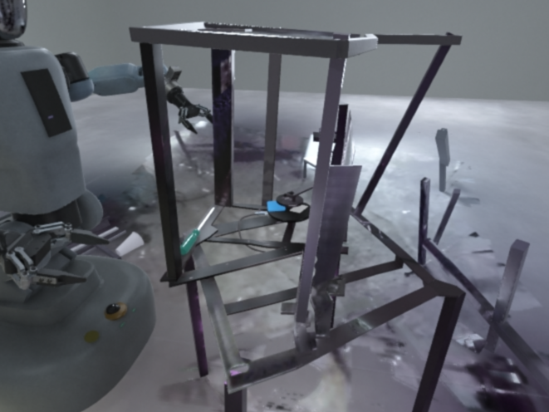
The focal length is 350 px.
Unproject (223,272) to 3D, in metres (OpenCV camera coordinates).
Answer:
(-0.117, 0.151, 0.804)

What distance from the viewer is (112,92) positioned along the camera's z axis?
4.205 ft

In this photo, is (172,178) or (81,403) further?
(81,403)

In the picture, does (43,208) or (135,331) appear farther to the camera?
(135,331)

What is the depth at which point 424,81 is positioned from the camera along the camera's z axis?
818 millimetres

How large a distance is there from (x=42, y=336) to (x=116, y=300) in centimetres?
20.9

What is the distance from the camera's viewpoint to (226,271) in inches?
31.76

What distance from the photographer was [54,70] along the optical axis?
85.1 centimetres

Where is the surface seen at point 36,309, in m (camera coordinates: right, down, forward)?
(-0.667, 0.290, 0.999)

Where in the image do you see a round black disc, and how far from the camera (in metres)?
[285, 214], 0.932 metres

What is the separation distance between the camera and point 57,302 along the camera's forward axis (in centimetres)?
102.3

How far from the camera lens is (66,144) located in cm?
88.0

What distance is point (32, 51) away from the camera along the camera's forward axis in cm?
80.8

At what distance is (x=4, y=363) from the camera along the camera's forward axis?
93.5cm

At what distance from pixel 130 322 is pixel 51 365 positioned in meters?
0.229

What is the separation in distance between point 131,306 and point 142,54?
850mm

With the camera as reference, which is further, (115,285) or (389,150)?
(115,285)

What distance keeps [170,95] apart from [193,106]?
87mm
